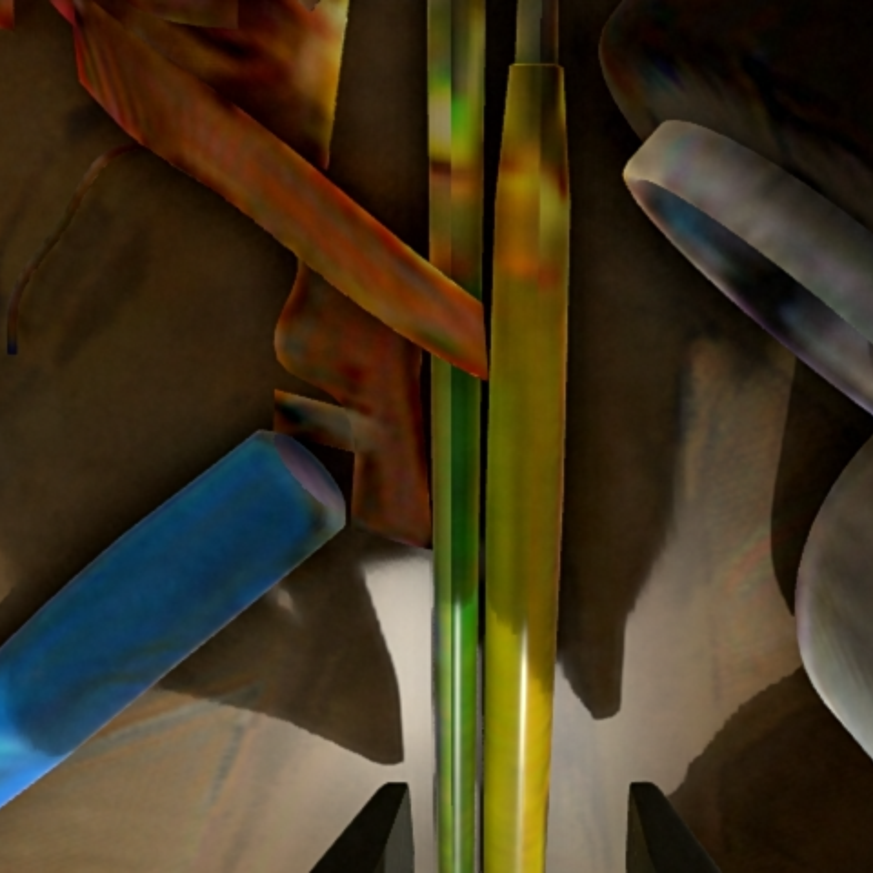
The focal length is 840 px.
Current distance from fingertips to the green yellow rod at 461,661? Roughly 0.9 inches.
Need the left-right offset of the spot at 586,466 wrt the fingertips. Should be 0.3 inches to the right.
What is the lateral distance, with direction, from the gripper tips to the spot at 361,433? Roughly 0.7 inches to the left for the spot at 361,433.
What lateral offset do the fingertips have to make up to be aligned with the spot at 259,792? Should be 1.3 inches to the left.
Given the gripper's current pointing direction, how far ahead of the fingertips is the spot at 586,466? Around 0.5 inches forward.
Vertically, in the gripper's view, how far is the spot at 361,433 from the jaws' center line? Just 1.9 inches up.
